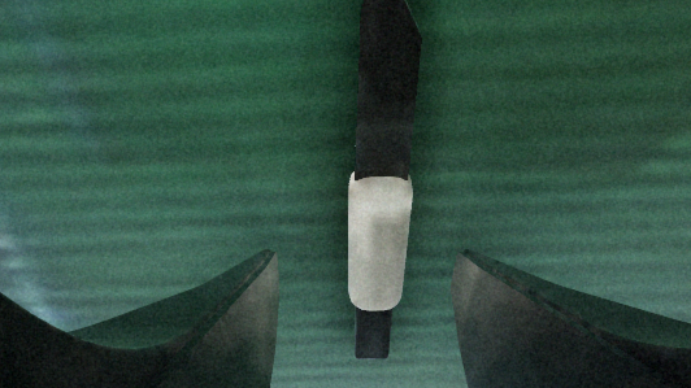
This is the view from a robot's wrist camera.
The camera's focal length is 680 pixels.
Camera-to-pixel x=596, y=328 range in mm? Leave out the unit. 69
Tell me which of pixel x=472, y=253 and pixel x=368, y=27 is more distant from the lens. pixel x=472, y=253
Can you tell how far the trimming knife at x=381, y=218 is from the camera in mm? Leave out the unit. 116
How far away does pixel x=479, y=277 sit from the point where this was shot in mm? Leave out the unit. 109
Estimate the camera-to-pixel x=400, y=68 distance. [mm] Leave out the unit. 98
